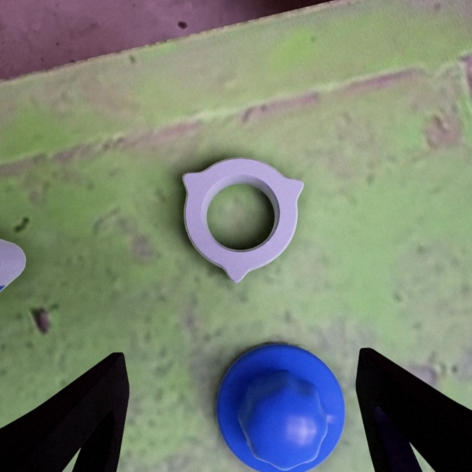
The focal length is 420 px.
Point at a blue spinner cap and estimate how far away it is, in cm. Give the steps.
Location: (290, 414)
Edges: (234, 363), (327, 456)
Size in pixels = √((327 - 234)² + (456 - 363)²) = 132 px
Actual size ≈ 5.5 cm
Distance = focal length · actual size / size in pixels = 420 · 5.5 / 132 = 17.5 cm
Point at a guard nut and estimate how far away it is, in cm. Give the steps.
Location: (234, 174)
Edges: (226, 273), (247, 157)
Size in pixels = √((247 - 226)² + (273 - 157)²) = 118 px
Actual size ≈ 4.9 cm
Distance = focal length · actual size / size in pixels = 420 · 4.9 / 118 = 17.4 cm
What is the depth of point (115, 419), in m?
0.102
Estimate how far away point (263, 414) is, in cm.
16.1
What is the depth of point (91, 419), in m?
0.087
